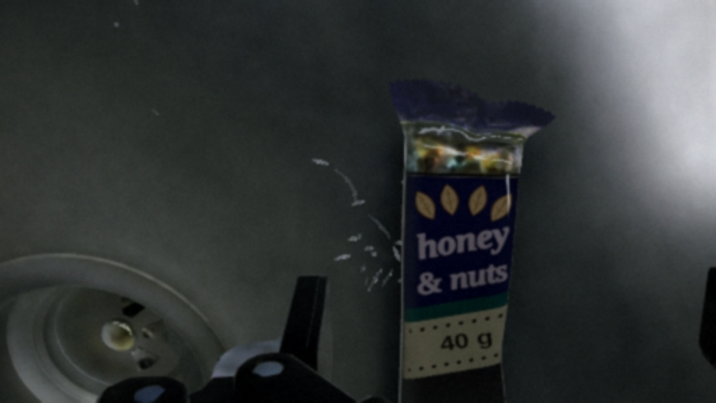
- distance between the candy bar at (464, 161) and the point at (669, 91) (inches): 2.5
- lens-to-candy bar at (464, 161) distance (inches): 7.5
- the point at (695, 139) depth (from camera) (inches): 8.0
- the point at (406, 335)–the point at (695, 139) distance (inches): 4.1
- the point at (199, 329) depth estimate (inches): 9.4
